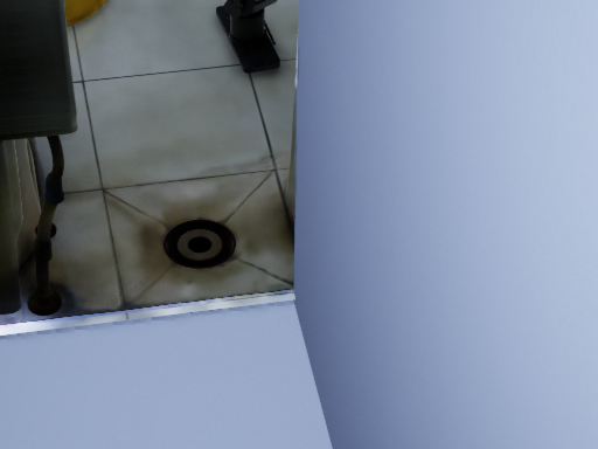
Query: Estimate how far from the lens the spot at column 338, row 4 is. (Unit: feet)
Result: Around 7.9 feet.
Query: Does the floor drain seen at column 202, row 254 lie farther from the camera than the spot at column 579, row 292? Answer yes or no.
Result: Yes
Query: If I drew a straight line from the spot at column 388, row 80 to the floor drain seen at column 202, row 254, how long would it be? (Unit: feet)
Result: The distance is about 3.5 feet.
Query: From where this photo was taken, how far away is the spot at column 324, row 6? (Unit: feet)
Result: 8.2 feet, roughly.
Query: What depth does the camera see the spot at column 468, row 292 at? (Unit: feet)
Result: Roughly 6.1 feet from the viewpoint.
